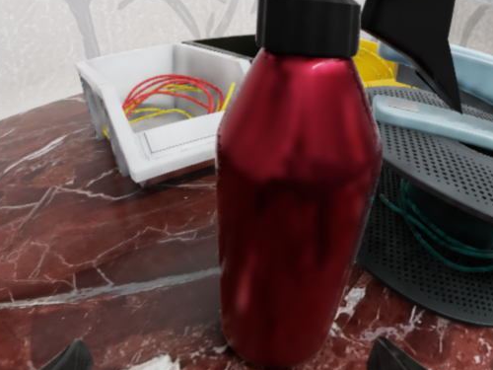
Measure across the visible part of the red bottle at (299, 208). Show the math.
Physical span: about 4.6 cm
Edges: (216, 208), (370, 208)
Span in the image = 370 - 216 = 154 px
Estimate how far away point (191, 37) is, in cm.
57.7
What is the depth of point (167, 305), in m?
0.170
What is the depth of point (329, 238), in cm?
9.1
